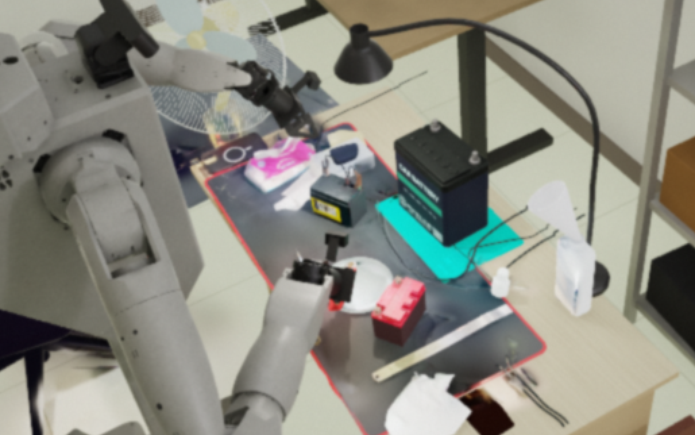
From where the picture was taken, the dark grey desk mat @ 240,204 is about 7.8 ft away.
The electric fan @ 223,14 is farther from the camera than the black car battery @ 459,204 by 1.7 ft.
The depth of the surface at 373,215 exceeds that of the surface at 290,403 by 2.3 ft.
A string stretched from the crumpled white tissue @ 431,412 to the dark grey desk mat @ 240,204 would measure 2.5 ft.
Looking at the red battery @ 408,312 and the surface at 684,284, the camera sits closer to the red battery @ 408,312.
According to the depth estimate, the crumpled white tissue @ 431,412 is 6.2 ft from the camera.
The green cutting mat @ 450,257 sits 7.1 ft from the camera.
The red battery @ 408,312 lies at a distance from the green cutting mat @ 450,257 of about 0.8 ft.
